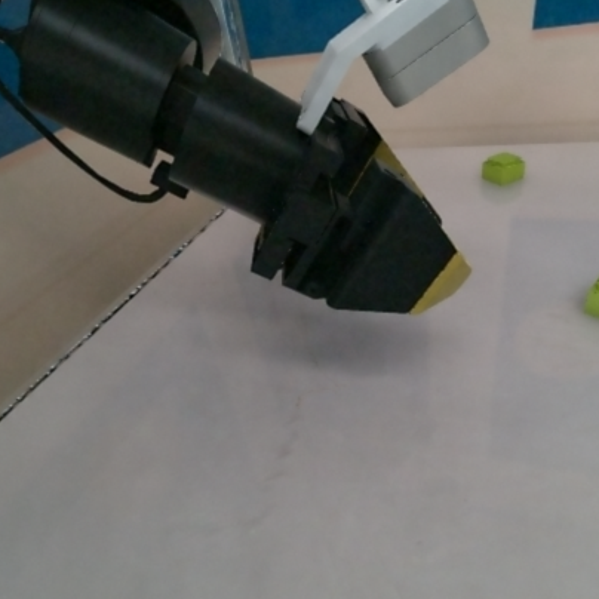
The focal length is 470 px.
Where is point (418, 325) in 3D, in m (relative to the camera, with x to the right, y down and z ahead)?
(0.088, 0.020, 0.336)

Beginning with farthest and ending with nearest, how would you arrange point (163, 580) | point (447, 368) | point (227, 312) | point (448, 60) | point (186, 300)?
point (186, 300) → point (227, 312) → point (447, 368) → point (163, 580) → point (448, 60)

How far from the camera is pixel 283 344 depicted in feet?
1.130

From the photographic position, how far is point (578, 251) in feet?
1.239

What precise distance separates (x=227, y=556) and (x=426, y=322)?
0.202m

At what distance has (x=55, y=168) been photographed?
1.480 feet

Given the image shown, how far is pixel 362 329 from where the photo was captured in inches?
13.49

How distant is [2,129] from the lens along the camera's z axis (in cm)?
40.5

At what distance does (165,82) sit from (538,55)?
558 mm

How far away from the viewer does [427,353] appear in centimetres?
31.0

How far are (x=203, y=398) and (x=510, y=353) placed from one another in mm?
204

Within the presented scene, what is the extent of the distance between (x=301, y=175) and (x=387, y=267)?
0.050 meters

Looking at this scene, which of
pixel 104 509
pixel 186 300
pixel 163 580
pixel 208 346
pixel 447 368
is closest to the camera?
pixel 163 580

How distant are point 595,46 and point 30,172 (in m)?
0.620

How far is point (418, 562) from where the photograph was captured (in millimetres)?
201

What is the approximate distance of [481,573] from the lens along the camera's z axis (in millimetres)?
193

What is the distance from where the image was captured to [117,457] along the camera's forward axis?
0.285 m

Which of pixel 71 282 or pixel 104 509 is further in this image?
pixel 71 282

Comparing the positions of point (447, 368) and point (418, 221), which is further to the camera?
point (447, 368)

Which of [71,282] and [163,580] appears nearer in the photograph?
[163,580]

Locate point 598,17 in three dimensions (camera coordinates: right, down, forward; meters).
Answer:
(0.342, -0.320, 0.526)

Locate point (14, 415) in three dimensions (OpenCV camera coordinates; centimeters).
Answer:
(-19.4, 8.1, 33.2)

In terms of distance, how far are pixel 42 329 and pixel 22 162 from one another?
0.482 feet
